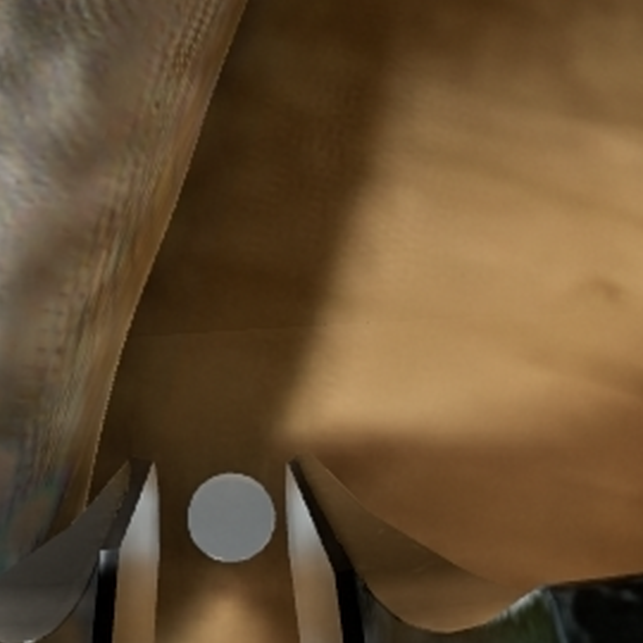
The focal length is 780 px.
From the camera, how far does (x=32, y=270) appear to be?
10.7 cm

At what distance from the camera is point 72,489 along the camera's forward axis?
132mm

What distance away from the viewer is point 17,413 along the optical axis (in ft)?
0.36

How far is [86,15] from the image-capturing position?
107 mm

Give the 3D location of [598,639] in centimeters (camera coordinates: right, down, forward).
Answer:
(1.5, 1.6, 3.6)

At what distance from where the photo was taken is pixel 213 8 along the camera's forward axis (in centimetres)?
13.7

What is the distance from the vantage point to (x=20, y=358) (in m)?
0.11

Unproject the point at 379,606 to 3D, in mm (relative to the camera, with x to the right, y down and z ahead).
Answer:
(7, 29, 77)

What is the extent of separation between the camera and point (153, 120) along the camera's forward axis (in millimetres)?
122

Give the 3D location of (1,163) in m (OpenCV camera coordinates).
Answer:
(-0.044, -0.023, 0.101)

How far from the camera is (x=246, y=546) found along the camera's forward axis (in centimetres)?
14.7

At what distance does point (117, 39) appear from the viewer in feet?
0.37
